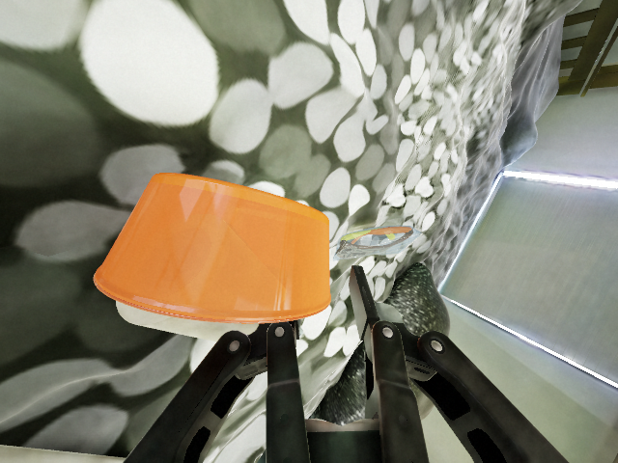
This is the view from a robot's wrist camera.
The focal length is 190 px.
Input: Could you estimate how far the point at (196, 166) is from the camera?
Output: Roughly 12.0cm
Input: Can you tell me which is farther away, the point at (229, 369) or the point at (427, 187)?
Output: The point at (427, 187)
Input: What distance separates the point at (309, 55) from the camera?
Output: Roughly 11.0cm
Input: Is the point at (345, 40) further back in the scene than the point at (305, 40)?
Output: Yes
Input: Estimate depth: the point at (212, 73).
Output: Roughly 9.1cm
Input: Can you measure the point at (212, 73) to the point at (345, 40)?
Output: Roughly 11.3cm
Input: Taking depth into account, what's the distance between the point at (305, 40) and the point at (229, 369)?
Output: Roughly 16.2cm
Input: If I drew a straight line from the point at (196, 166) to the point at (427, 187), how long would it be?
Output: Roughly 39.0cm
